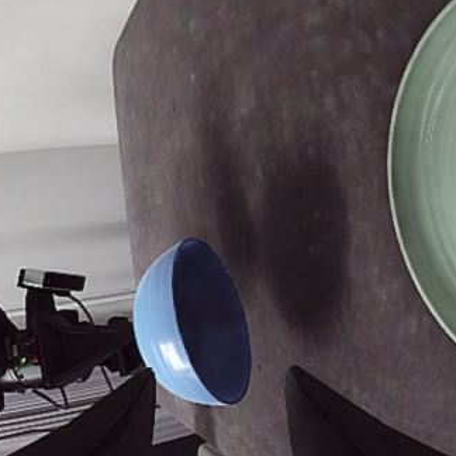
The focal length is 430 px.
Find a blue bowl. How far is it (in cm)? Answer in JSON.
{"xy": [200, 330], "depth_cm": 39.7}
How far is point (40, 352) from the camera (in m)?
0.326
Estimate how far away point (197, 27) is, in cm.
46.9
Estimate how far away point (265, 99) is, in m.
0.372
